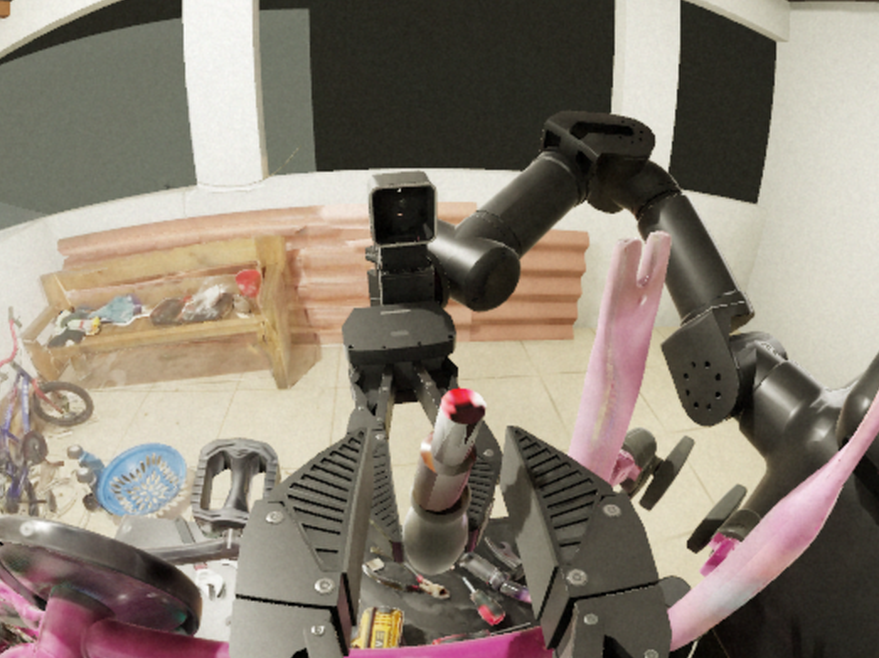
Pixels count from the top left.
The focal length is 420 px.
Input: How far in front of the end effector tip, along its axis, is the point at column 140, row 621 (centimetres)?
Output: 1.3 centimeters
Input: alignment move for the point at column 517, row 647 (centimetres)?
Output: right by 6.7 centimeters, down by 20.3 centimeters
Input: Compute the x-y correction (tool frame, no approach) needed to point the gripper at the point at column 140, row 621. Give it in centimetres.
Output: left by 21.9 centimeters, down by 18.8 centimeters
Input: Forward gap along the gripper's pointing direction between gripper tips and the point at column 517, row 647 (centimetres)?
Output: 2.9 centimeters
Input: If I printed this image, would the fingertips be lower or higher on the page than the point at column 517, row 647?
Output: higher
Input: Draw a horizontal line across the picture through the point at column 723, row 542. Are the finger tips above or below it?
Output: above
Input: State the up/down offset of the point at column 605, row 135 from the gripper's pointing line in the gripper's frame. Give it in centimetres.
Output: up by 17.6 centimeters
